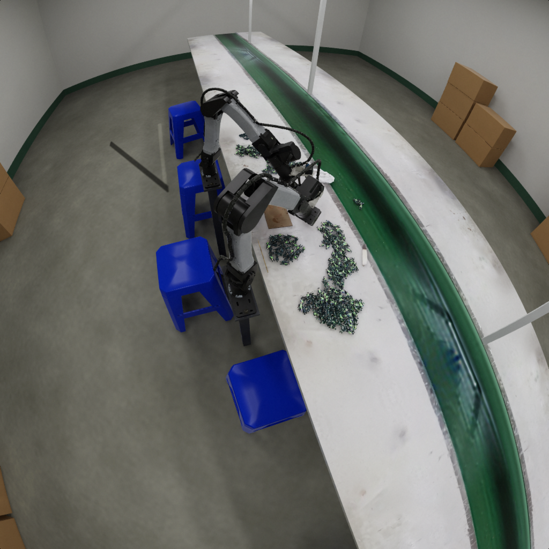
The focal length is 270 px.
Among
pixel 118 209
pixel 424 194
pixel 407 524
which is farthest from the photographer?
pixel 118 209

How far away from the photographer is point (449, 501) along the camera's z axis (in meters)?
0.548

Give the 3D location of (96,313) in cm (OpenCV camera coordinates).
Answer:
(-122.4, 27.1, 154.1)

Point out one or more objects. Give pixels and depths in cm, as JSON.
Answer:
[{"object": "blue stool", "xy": [184, 268], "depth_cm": 124.7}]

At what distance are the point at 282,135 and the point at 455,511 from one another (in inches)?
76.25

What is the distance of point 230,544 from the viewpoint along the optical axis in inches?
36.57

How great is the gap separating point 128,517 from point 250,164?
2114 mm

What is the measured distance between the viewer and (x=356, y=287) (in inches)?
36.84

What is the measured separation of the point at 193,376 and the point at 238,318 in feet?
2.625

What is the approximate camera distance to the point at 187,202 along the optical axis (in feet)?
5.277

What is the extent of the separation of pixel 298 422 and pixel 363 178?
135.5 centimetres

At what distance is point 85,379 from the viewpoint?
1320 mm

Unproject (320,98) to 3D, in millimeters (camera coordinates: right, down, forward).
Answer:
(344, -1319, 1690)

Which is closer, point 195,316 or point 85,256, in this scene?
point 195,316

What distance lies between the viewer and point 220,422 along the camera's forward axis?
4.278 feet

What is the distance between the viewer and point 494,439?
650 mm

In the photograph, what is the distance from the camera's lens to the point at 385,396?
2.461 feet

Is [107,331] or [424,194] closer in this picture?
[424,194]
